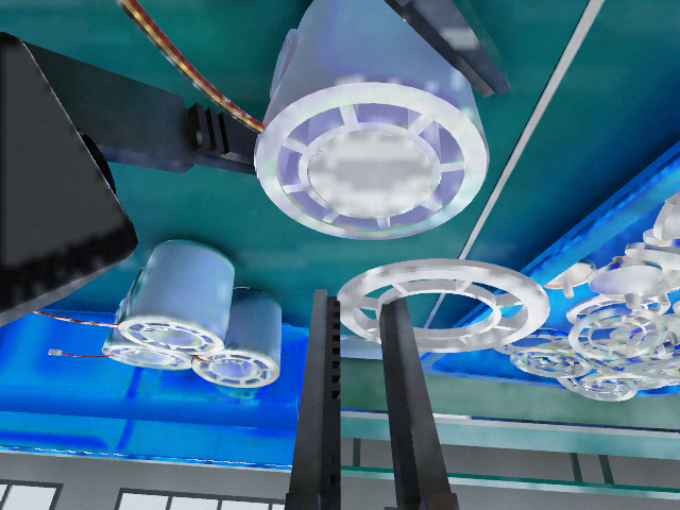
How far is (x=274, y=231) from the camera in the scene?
0.748ft

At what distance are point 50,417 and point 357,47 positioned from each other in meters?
0.306

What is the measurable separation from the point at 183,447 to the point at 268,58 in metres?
0.238

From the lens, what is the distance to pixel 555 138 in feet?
0.520

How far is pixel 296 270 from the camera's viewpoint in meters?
0.267

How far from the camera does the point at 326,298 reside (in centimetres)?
11.4

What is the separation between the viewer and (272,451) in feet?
0.848

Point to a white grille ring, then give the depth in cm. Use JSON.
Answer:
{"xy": [500, 330], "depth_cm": 12.5}

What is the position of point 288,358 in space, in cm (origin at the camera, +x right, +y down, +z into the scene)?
(-4.0, 8.0, 31.3)

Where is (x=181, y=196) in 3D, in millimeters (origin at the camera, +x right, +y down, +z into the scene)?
(-80, -30, 205)

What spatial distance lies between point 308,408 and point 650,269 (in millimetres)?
192

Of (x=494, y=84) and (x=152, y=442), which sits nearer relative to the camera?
(x=494, y=84)

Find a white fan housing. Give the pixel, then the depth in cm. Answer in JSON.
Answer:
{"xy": [386, 68], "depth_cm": 8.2}

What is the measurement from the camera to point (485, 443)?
987mm

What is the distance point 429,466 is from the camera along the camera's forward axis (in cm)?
7.9

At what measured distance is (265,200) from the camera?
0.669 feet

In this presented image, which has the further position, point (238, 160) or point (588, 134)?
point (588, 134)

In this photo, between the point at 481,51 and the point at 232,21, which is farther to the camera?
the point at 232,21

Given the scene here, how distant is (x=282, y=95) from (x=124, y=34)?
79mm
